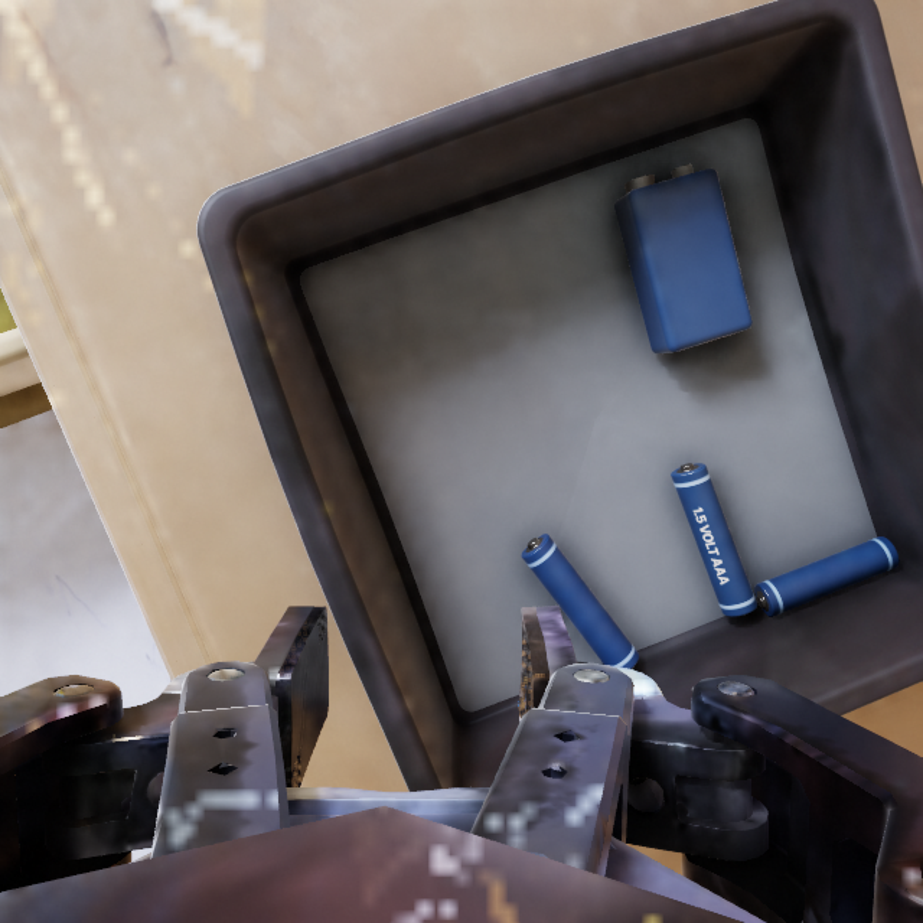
Along the gripper's pointing direction, the battery at [710, 528] lies ahead of the fingertips by 9.7 centimetres.
Along the gripper's pointing direction, point [854, 642] lies ahead of the fingertips by 7.7 centimetres.
Along the gripper's pointing direction, the block battery at [687, 315] lies ahead of the fingertips by 9.2 centimetres.
Along the gripper's pointing direction, point [397, 110] lies ahead of the fingertips by 10.4 centimetres.
Along the gripper's pointing direction, point [897, 147] lies ahead of the fingertips by 6.6 centimetres.
Relative to the jaws, the side-to-side position of the battery at [710, 528] is 7.8 centimetres to the right.
